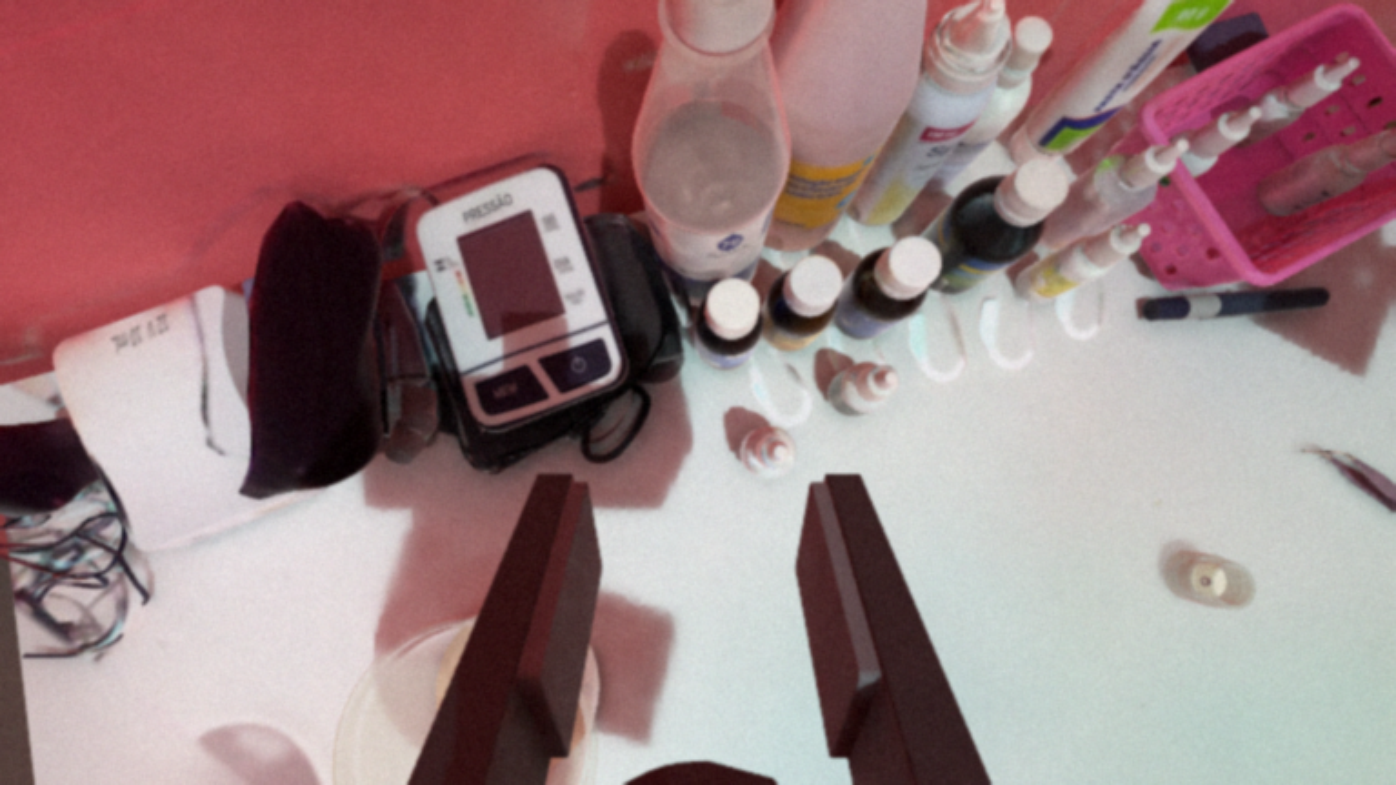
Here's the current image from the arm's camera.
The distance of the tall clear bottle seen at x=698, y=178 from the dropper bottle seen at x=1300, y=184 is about 0.402 m.
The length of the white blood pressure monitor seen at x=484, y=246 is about 0.136 m.
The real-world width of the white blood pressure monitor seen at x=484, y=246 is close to 0.093 m.
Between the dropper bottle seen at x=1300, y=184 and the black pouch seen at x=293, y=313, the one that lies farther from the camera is the dropper bottle.
